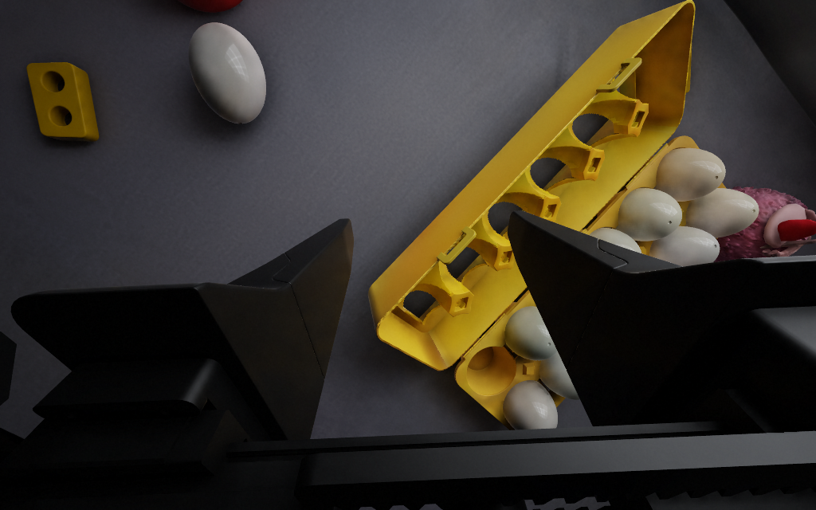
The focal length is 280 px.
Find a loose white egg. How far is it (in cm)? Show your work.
Location: (244, 92)
Edges: (196, 88), (258, 57)
Span in the image = √((258 − 196)² + (88 − 57)²) = 69 px
True span ≈ 4.1 cm
Depth = focal length × true span / span in the image = 280 × 4.1 / 69 = 16.6 cm
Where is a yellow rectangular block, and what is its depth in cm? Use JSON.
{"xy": [45, 84], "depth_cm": 17.6}
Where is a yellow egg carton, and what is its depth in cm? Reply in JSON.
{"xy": [467, 300], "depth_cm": 19.3}
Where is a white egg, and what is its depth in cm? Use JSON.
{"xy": [523, 413], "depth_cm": 21.1}
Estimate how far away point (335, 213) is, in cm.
22.0
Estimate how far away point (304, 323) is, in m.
0.071
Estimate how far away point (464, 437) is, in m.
0.045
